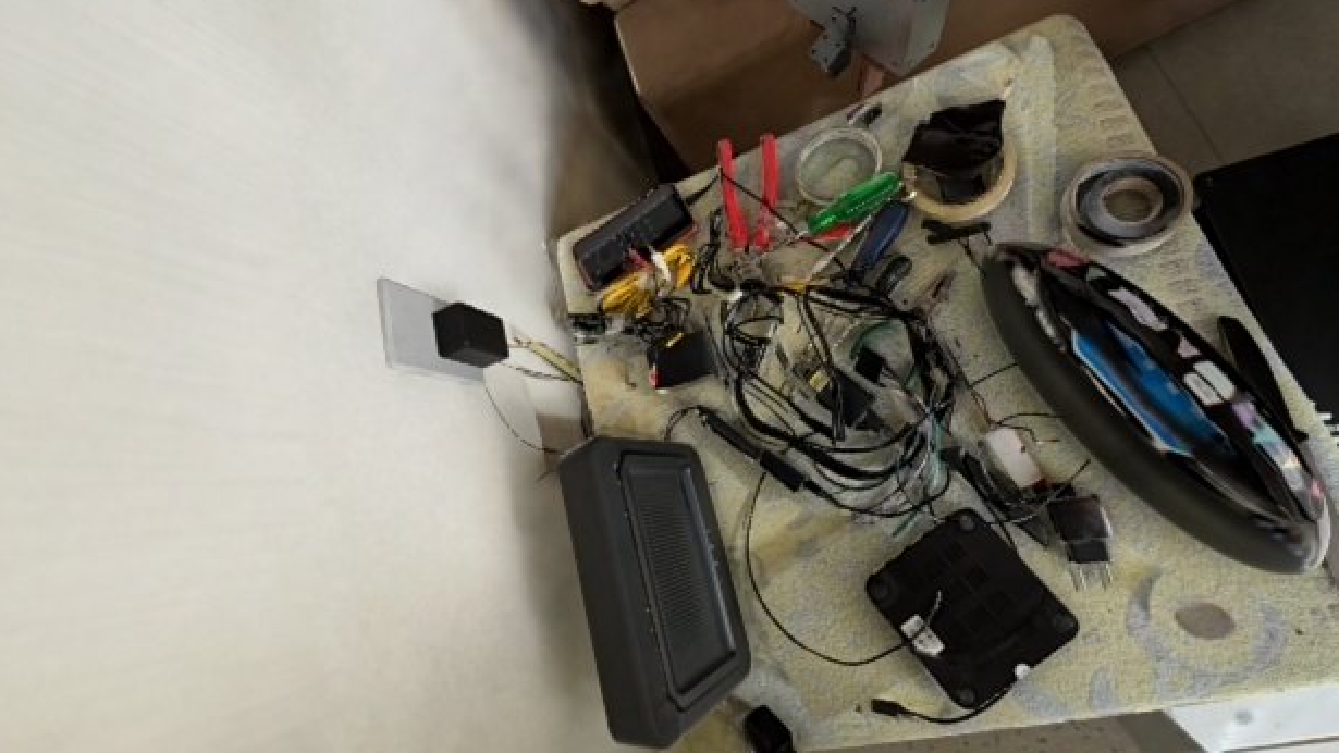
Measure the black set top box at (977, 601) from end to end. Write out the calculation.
Physical span ≈ 12.7 cm
Endpoints: (912, 654), (1025, 563)
Apparent span = sqrt((1025 - 912)^2 + (654 - 563)^2) = 145 px
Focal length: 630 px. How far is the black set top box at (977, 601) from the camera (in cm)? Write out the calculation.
Distance from the camera = focal length * physical span / apparent span = 630 * 12.7 / 145 = 55.2 cm
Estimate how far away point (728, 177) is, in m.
0.734
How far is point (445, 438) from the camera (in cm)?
52.8
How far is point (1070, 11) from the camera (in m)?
1.121
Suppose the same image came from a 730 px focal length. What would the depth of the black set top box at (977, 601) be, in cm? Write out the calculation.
Distance from the camera = focal length * physical span / apparent span = 730 * 12.7 / 145 = 63.9 cm
